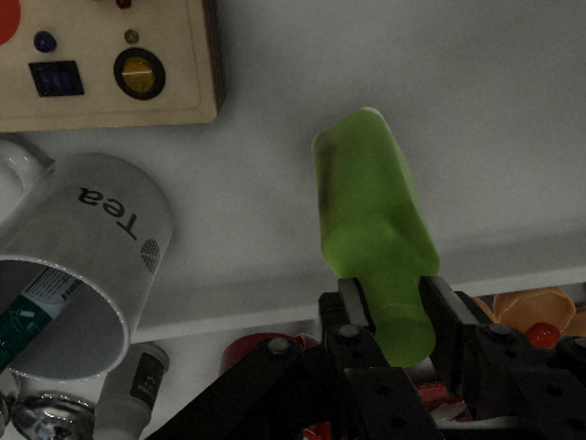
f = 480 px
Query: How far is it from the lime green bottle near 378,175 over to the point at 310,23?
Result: 10.0 centimeters
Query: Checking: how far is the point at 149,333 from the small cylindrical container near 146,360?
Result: 5.0 centimeters
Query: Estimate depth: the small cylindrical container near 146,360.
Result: 34.7 centimeters
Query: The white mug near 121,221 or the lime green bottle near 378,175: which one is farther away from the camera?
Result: The white mug
